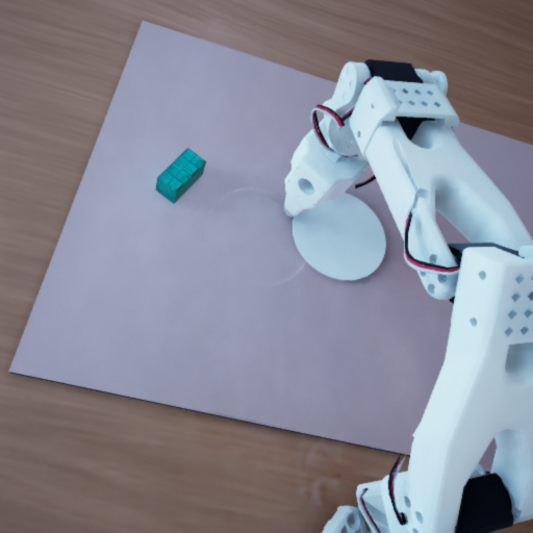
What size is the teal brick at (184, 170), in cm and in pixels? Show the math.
Real size ≈ 4.4 cm
Endpoints: (162, 194), (198, 156)
Size in pixels = sqrt((198 - 162)^2 + (194 - 156)^2) = 52 px
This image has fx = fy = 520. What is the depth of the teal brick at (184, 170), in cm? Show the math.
Distance = focal length * real size / size in pixels = 520 * 4.4 / 52 = 44.0 cm
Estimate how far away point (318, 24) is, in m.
0.58
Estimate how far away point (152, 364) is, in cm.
38.1
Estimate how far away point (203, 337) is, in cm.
39.9
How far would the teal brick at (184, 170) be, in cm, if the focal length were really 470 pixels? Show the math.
Distance = focal length * real size / size in pixels = 470 * 4.4 / 52 = 39.8 cm
